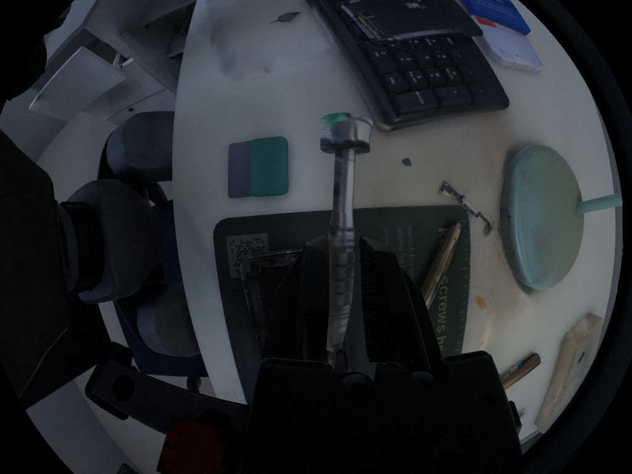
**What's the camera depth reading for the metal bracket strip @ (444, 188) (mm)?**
Around 158 mm.

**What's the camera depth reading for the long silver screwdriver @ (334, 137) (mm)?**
Depth: 85 mm.

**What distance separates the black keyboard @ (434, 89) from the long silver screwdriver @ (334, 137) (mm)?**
About 123 mm apart.

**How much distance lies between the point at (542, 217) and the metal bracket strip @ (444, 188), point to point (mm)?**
Roughly 103 mm.

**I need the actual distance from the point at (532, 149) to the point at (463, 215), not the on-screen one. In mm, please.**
Best guess: 103 mm.

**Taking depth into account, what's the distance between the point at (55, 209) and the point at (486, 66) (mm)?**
It's about 392 mm.

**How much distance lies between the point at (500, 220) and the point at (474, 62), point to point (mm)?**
About 150 mm.

